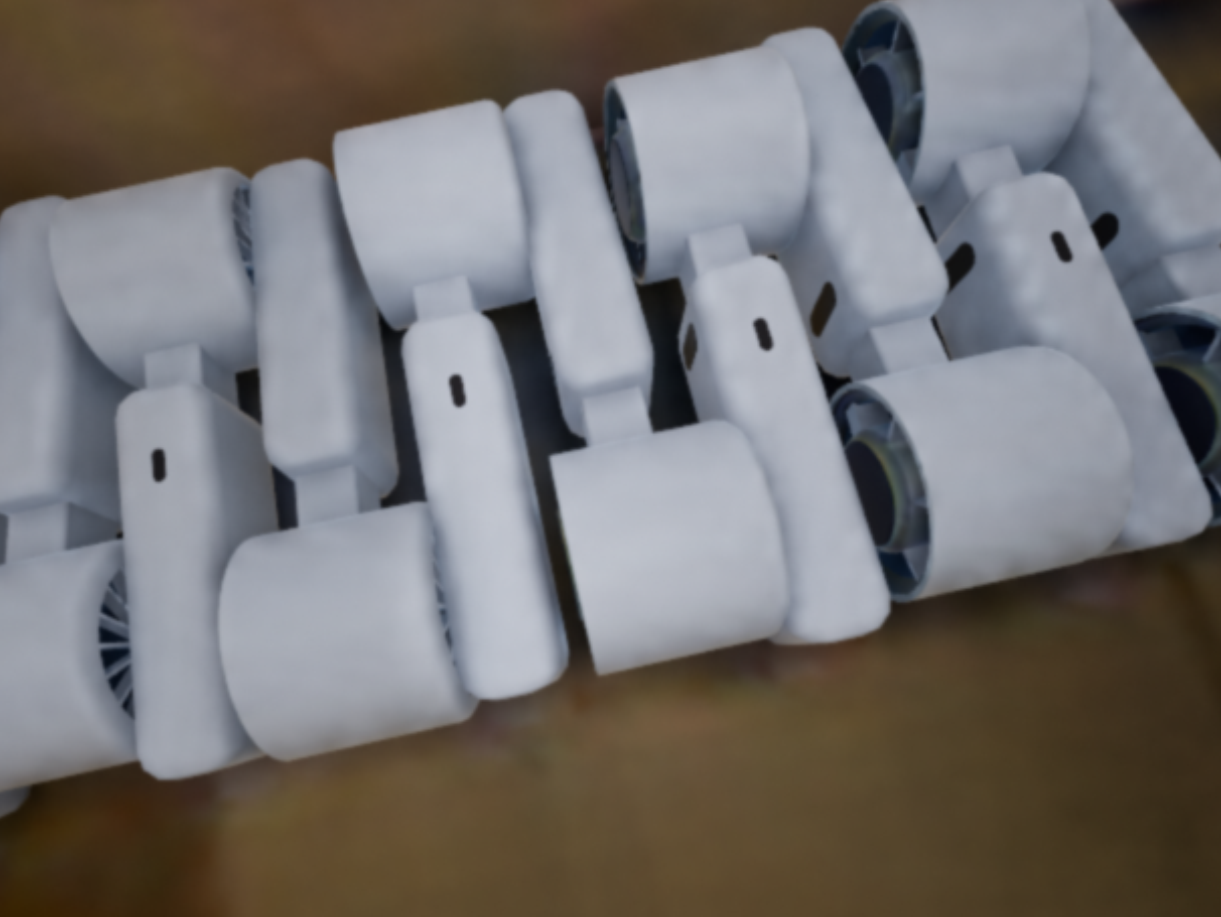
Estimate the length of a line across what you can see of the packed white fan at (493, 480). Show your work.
Physical size ≈ 15.2 cm
Edge pixels: (413, 115), (540, 689)
Apparent size = √((540 − 413)² + (689 − 115)²) = 588 px
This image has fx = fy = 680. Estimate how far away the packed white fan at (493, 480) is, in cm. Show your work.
Depth = focal length × physical size / apparent size = 680 × 15.2 / 588 = 17.6 cm
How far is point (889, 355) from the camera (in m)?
0.174
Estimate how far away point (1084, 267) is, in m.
0.169
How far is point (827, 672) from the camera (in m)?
0.189
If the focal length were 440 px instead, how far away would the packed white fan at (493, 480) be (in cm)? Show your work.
Depth = focal length × physical size / apparent size = 440 × 15.2 / 588 = 11.4 cm
